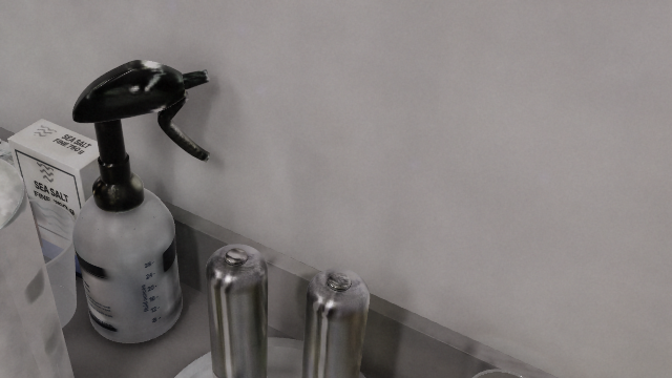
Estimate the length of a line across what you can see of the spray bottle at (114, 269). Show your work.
Physical size ≈ 9.4 cm
Edges: (81, 274), (177, 260)
Size in the image = √((177 - 81)² + (274 - 260)²) = 97 px
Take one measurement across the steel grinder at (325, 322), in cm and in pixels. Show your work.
Physical size ≈ 4.8 cm
Edges: (304, 321), (366, 325)
Size in the image = √((366 - 304)² + (325 - 321)²) = 62 px
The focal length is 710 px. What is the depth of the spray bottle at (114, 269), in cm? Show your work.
Depth = focal length × physical size / size in the image = 710 × 9.4 / 97 = 68.8 cm
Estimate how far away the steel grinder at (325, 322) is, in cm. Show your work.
Depth = focal length × physical size / size in the image = 710 × 4.8 / 62 = 55.0 cm
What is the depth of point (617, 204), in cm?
52.1
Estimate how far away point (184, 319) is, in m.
0.792
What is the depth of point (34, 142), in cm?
74.4
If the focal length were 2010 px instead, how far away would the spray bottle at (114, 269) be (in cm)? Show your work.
Depth = focal length × physical size / size in the image = 2010 × 9.4 / 97 = 194.8 cm
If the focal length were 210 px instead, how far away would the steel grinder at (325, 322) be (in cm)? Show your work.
Depth = focal length × physical size / size in the image = 210 × 4.8 / 62 = 16.3 cm
